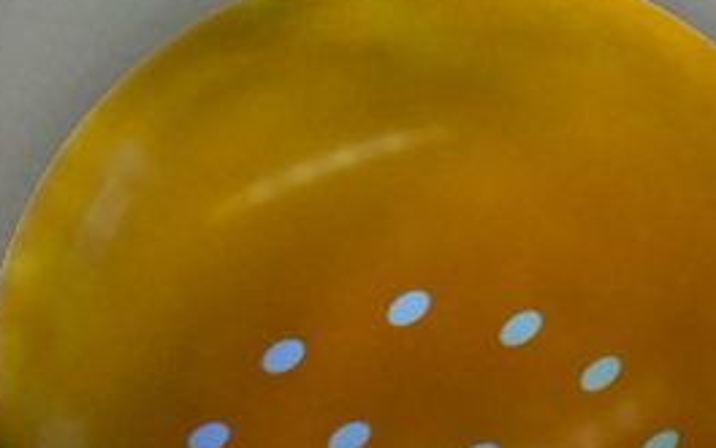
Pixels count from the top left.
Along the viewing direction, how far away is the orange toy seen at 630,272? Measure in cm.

9.6 cm

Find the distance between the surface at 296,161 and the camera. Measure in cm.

9.5 cm

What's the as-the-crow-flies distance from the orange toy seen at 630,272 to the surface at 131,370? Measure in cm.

3.5 cm

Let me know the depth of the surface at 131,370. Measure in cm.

9.7 cm

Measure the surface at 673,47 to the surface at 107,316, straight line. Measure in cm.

4.5 cm

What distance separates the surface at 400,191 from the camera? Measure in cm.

9.4 cm

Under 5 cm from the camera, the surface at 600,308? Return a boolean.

false

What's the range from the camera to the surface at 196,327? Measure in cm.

9.6 cm

